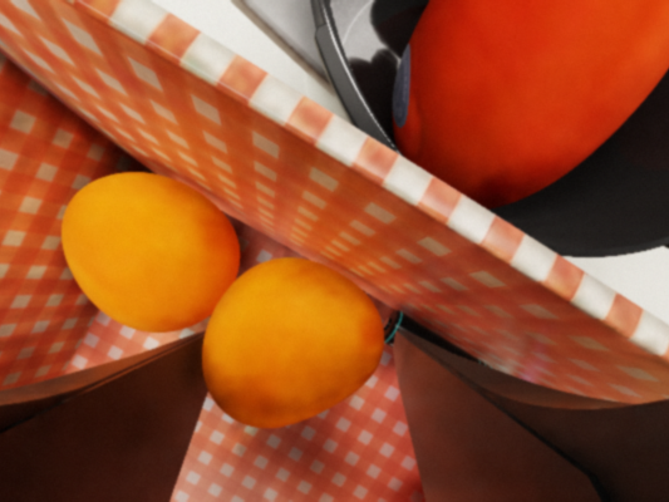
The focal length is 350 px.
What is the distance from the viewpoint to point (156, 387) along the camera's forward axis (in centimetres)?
8.4

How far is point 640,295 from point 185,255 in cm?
18.6

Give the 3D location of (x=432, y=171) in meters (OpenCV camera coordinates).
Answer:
(0.029, -0.023, 0.103)

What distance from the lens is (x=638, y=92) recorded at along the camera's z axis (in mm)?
71

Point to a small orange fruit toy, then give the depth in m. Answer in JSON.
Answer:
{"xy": [304, 314], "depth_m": 0.099}

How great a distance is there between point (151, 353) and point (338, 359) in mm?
49

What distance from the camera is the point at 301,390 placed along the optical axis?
0.325 feet

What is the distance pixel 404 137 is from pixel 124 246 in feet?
0.28

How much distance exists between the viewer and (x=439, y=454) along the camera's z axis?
0.08 metres

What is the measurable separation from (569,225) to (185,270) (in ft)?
0.34

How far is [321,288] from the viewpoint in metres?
0.11

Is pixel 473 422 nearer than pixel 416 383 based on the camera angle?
Yes

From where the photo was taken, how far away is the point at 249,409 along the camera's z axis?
10.0cm

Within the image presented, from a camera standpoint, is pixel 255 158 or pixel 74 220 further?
pixel 74 220

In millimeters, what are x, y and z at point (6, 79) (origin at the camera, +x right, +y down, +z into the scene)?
(-76, -40, 80)

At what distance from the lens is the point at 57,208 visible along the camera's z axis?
104mm

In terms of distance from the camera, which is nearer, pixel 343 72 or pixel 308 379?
pixel 343 72

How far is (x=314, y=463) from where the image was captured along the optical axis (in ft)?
0.48
